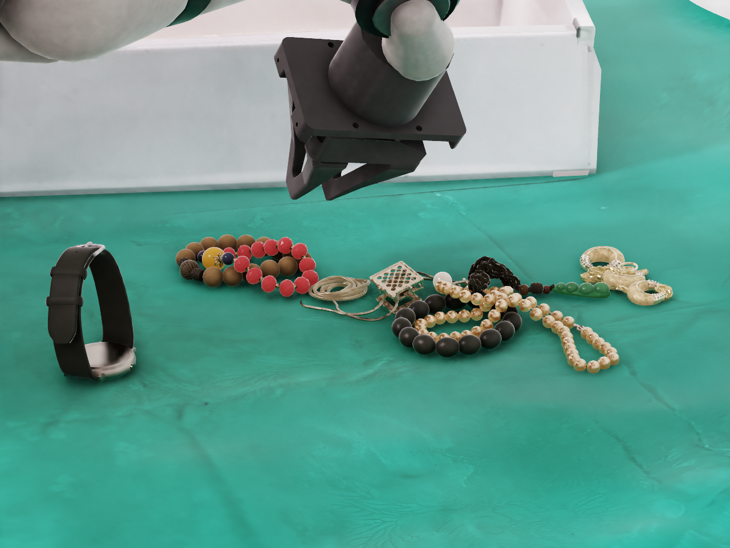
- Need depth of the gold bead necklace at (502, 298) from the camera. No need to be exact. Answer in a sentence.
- In camera coordinates, the gold bead necklace at (502, 298) has a depth of 136 centimeters.
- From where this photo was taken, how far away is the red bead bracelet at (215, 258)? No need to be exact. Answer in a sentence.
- The estimated depth of the red bead bracelet at (215, 258) from the camera is 142 centimeters.
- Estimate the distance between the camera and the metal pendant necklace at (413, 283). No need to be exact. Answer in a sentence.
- Looking through the camera, the metal pendant necklace at (413, 283) is about 139 centimeters away.
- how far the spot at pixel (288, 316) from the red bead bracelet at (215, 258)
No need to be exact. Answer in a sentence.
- Taking depth into account, the spot at pixel (288, 316) and the red bead bracelet at (215, 258) are 7 centimeters apart.
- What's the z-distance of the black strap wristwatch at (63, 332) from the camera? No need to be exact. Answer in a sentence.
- Seen from the camera, the black strap wristwatch at (63, 332) lies at a depth of 128 centimeters.
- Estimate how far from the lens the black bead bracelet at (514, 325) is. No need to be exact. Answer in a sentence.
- The range from the camera to the black bead bracelet at (514, 325) is 135 centimeters.
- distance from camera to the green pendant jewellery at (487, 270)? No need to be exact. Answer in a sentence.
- The scene depth at the green pendant jewellery at (487, 270) is 140 centimeters.
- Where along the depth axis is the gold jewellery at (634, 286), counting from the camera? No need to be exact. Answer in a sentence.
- The range from the camera to the gold jewellery at (634, 286) is 139 centimeters.
